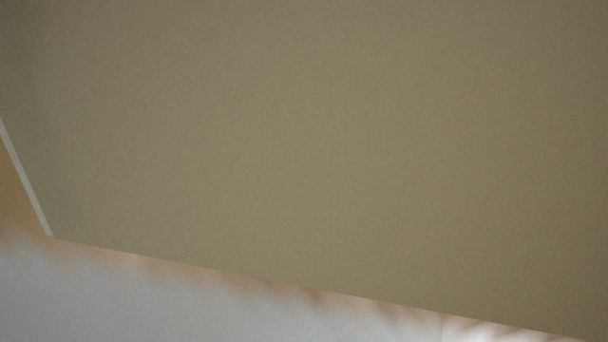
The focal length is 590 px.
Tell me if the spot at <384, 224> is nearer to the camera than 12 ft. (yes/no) yes
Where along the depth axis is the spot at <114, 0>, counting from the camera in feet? 8.1 ft
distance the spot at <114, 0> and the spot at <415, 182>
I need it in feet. 4.9 ft
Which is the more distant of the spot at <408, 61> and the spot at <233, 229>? the spot at <233, 229>
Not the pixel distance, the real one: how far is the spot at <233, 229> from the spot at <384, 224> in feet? 2.7 ft
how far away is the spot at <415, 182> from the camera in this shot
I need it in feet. 8.5 ft
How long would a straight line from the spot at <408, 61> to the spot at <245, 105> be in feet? 2.5 ft
